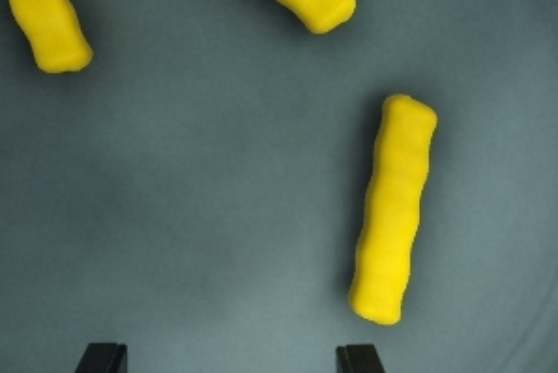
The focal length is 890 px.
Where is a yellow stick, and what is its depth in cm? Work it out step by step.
Pixel: (409, 150)
Edge pixels: (372, 320), (411, 98)
Apparent span = sqrt((411 - 372)^2 + (320 - 98)^2) = 225 px
Actual span ≈ 5.2 cm
Depth = focal length * actual span / apparent span = 890 * 5.2 / 225 = 20.6 cm
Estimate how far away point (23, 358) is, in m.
0.22
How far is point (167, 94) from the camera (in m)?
0.22
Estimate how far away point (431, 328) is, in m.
0.22
